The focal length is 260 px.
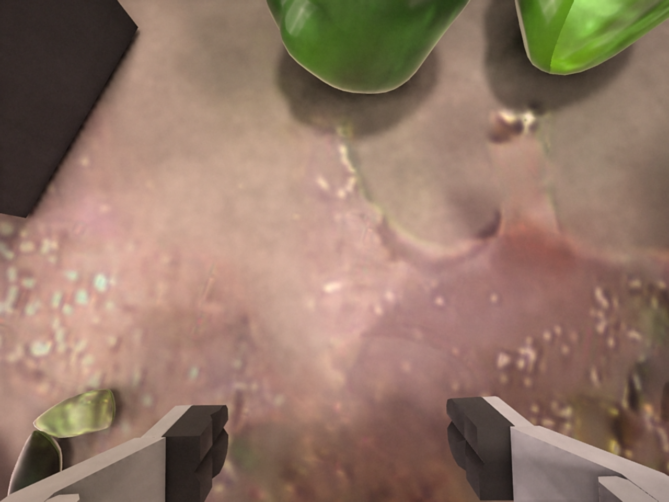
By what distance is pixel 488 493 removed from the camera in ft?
0.210

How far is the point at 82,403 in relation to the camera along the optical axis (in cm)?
13.9

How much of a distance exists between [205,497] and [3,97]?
19.9cm

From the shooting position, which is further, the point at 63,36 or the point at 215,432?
the point at 63,36

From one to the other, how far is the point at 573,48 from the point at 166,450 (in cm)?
23.5

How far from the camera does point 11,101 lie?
131 millimetres

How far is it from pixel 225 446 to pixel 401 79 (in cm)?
18.3

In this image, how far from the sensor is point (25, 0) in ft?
0.397

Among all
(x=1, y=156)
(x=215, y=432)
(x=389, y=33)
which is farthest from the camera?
(x=1, y=156)

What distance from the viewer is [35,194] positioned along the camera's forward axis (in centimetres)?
15.7

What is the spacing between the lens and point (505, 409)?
7.2cm

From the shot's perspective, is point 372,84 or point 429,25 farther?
point 372,84

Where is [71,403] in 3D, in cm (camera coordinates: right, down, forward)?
(-14.1, 8.2, 14.0)

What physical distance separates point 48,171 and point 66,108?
0.128ft

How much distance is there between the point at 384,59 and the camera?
0.127 m

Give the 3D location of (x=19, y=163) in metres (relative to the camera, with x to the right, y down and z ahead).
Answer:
(-0.174, -0.048, 0.143)

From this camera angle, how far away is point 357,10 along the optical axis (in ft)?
0.350

